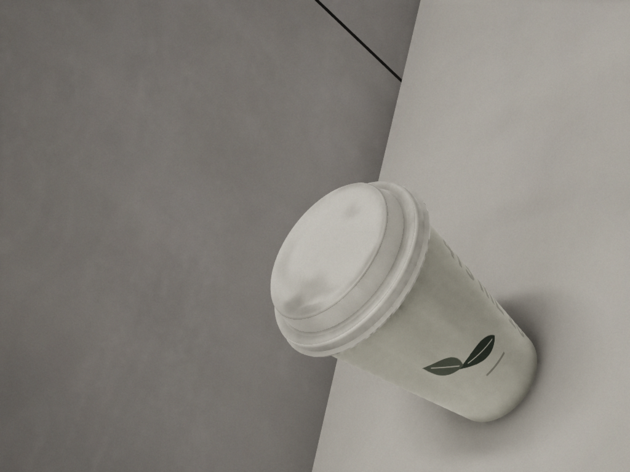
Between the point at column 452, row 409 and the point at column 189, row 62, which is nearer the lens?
point at column 452, row 409
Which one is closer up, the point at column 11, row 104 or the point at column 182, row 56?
point at column 11, row 104
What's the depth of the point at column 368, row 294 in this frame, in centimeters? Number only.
45.2
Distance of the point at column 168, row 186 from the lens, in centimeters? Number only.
58.9
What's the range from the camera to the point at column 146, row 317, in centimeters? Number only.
55.4
